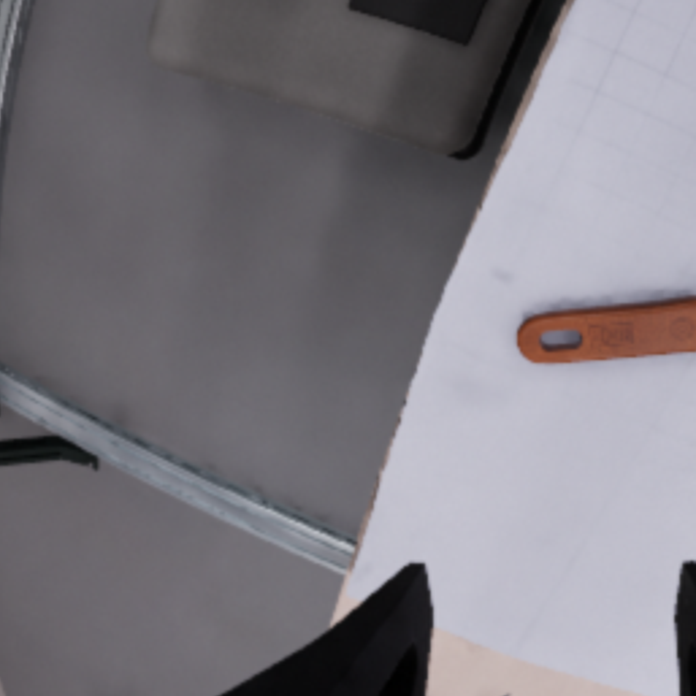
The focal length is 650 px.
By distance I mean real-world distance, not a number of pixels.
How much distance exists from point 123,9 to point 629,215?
104.1 centimetres

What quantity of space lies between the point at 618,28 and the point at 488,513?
25.8 cm

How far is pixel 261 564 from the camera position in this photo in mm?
1356

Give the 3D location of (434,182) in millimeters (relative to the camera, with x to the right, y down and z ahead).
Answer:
(119, -243, 937)

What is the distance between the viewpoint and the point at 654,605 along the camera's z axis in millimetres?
338

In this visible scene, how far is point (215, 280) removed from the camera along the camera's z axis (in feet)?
3.681

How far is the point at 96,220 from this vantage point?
1162 mm

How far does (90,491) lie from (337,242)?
34.69 inches

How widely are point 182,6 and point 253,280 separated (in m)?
0.471

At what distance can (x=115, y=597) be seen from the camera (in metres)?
1.600

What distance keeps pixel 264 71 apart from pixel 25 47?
0.661 metres

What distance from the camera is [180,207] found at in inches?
43.02

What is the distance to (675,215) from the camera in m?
0.258

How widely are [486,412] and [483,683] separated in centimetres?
24.5

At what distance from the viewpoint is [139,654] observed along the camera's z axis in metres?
1.685

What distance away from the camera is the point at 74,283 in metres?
1.233

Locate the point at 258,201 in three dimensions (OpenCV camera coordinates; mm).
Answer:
(-150, -235, 1041)

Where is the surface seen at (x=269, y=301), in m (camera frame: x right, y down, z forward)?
(-0.134, -0.078, 1.102)
